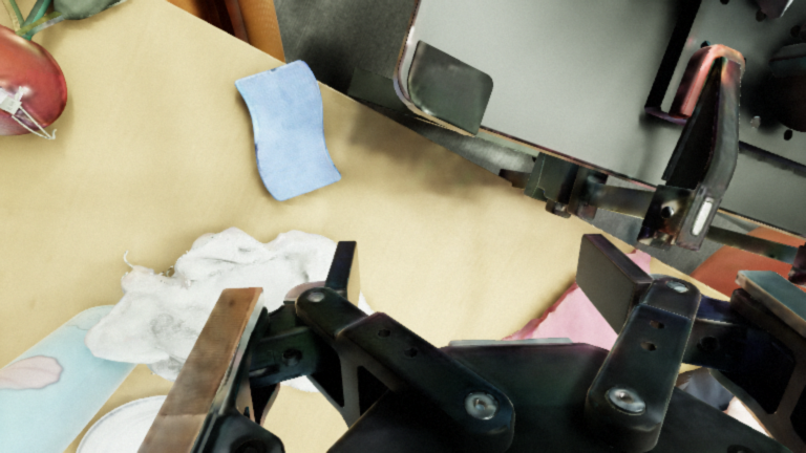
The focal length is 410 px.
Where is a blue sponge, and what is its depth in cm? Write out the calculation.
Pixel: (281, 108)
Edge pixels: (272, 69), (306, 192)
Apparent size = sqrt((306 - 272)^2 + (192 - 69)^2) = 128 px
Physical size ≈ 10.6 cm
Distance from the camera = focal length * physical size / apparent size = 410 * 10.6 / 128 = 34.0 cm
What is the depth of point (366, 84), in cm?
100.1
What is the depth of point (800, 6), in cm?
22.5
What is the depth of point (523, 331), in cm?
45.2
